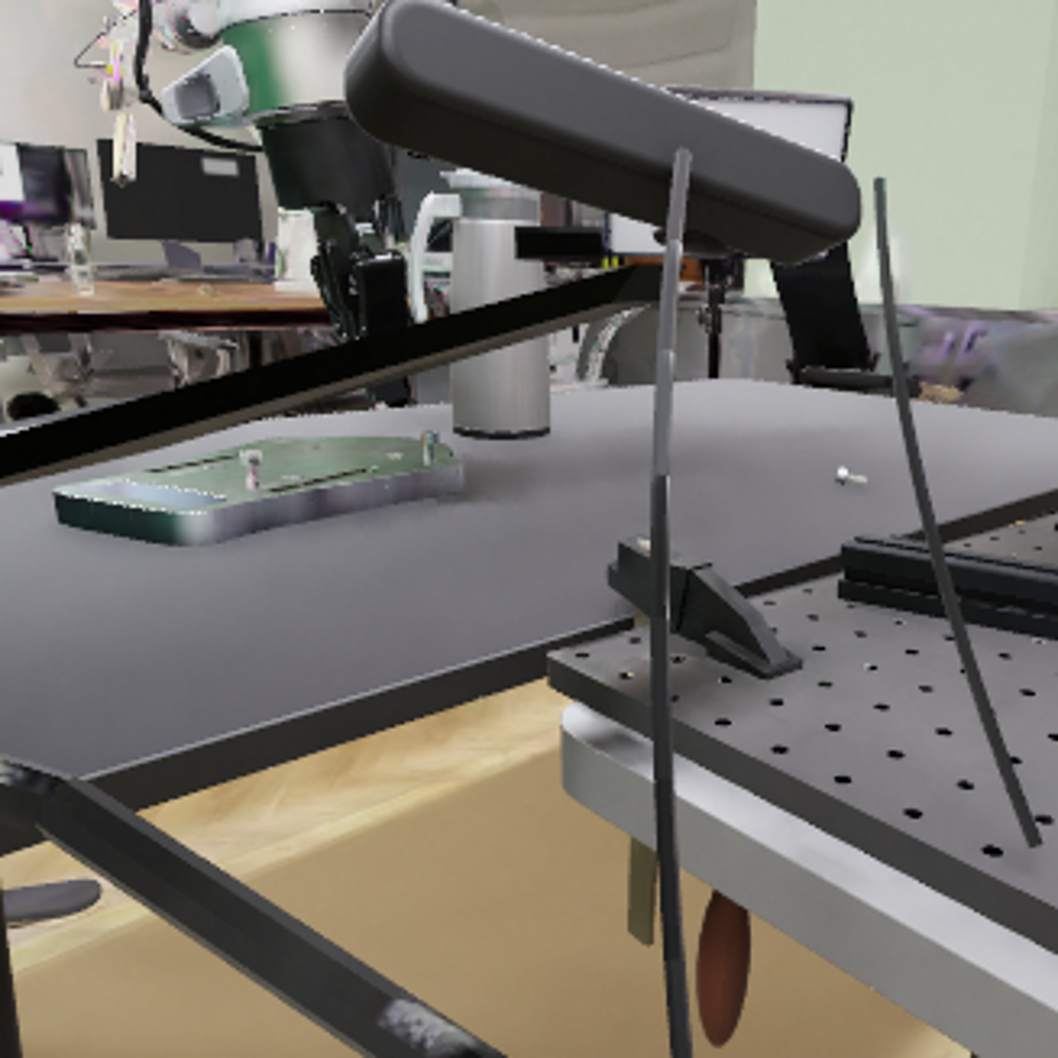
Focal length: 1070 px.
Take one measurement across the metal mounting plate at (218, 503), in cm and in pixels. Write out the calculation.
True size ≈ 27.6 cm
Opposite edges: (73, 527), (449, 447)
Size in the image = √((449 − 73)² + (527 − 447)²) = 384 px
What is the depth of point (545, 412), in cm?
103.1
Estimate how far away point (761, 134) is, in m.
0.349
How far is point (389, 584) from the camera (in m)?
0.570
